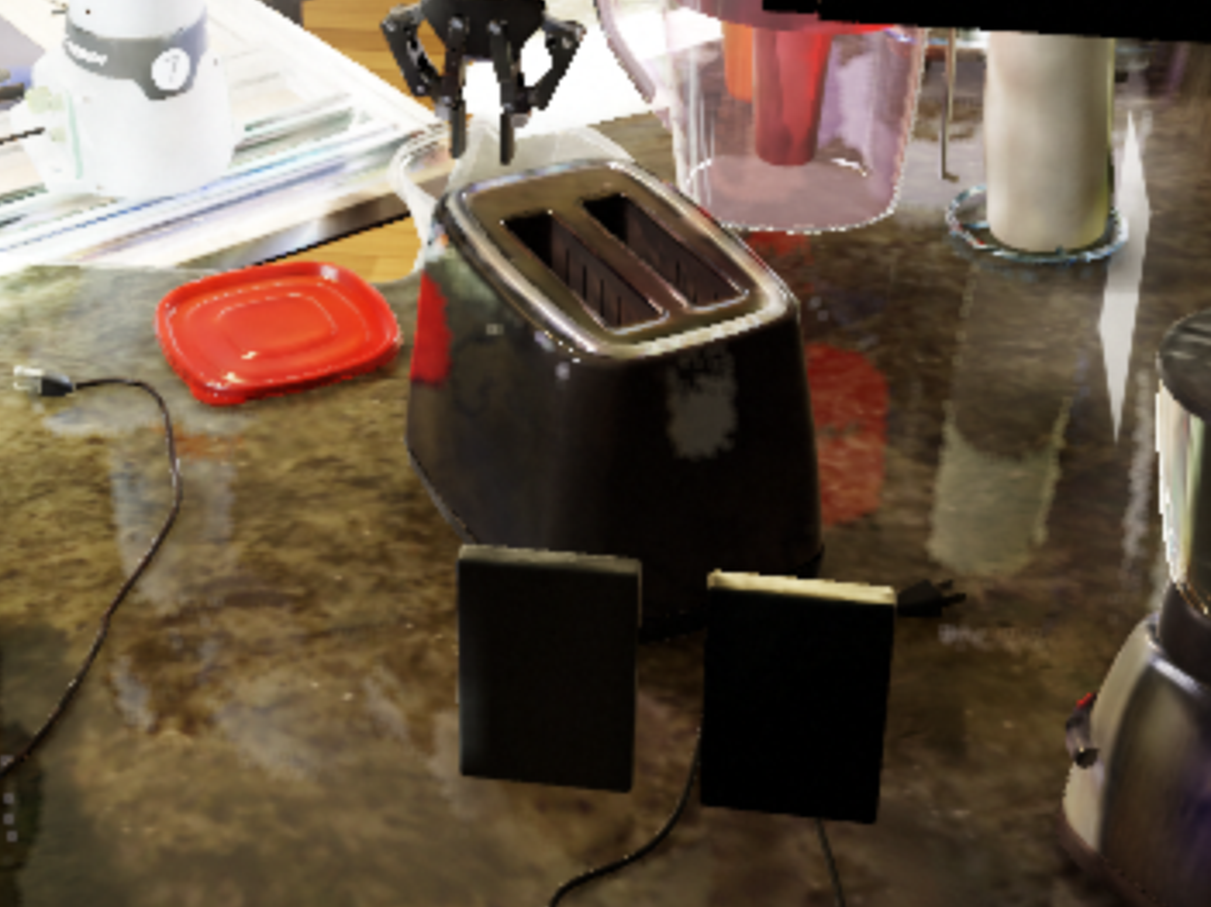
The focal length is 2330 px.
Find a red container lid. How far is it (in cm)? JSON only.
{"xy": [288, 350], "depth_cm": 156.8}
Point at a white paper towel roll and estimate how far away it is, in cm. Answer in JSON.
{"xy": [1040, 125], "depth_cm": 162.0}
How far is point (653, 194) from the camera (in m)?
1.378
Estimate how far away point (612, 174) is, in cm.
140.2
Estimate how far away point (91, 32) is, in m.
1.892
